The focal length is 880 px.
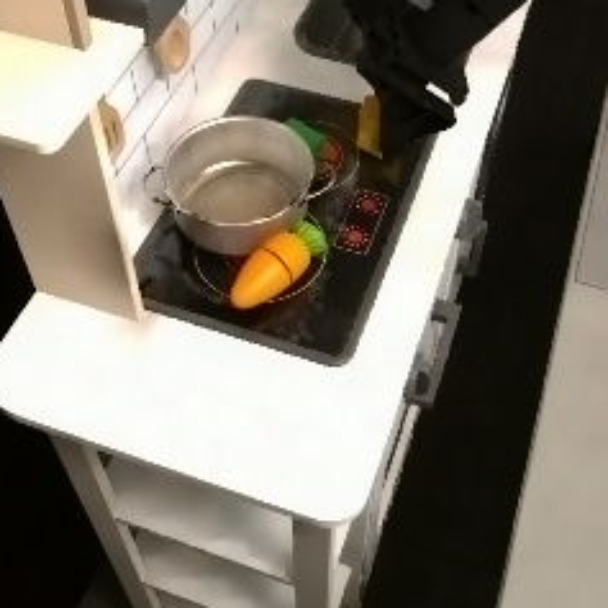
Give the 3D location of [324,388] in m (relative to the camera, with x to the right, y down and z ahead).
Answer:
(0.015, 0.060, 0.647)

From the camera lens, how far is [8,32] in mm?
467

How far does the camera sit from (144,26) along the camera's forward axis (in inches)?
18.42

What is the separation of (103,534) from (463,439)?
56.3 centimetres

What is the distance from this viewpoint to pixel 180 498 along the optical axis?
2.624 feet

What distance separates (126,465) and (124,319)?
192mm

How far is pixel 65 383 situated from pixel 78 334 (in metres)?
0.04

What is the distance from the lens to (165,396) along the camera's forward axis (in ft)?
2.11

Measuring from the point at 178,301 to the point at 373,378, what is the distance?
162mm

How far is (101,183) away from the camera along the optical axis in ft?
1.80

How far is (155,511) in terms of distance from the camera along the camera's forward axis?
2.603ft

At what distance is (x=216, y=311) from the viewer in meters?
0.68

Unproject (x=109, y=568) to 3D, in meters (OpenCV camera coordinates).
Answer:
(-0.242, 0.326, 1.141)

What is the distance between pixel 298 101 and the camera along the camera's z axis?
0.82 meters
